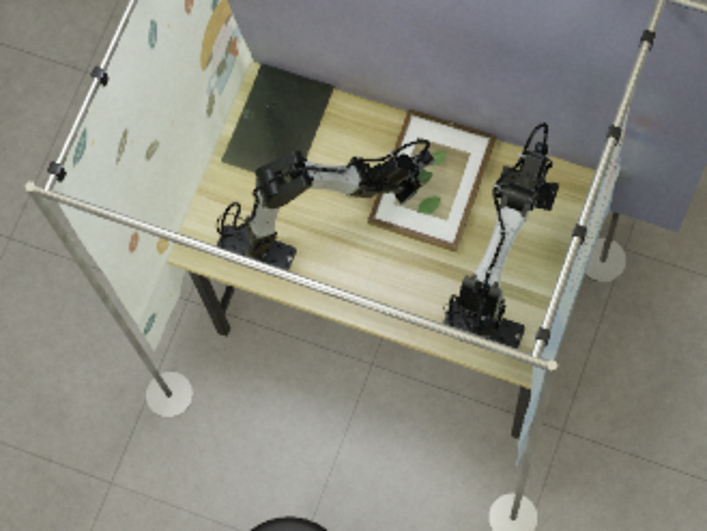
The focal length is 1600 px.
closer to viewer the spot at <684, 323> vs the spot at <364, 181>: The spot at <364, 181>.
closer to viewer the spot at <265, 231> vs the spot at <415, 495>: The spot at <265, 231>.
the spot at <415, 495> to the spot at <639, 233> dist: 1.06 m.
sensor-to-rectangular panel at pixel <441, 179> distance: 4.16 m.
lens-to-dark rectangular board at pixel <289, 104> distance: 4.27 m.
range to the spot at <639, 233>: 4.89 m.
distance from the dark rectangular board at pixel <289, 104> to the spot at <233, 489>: 1.18 m.
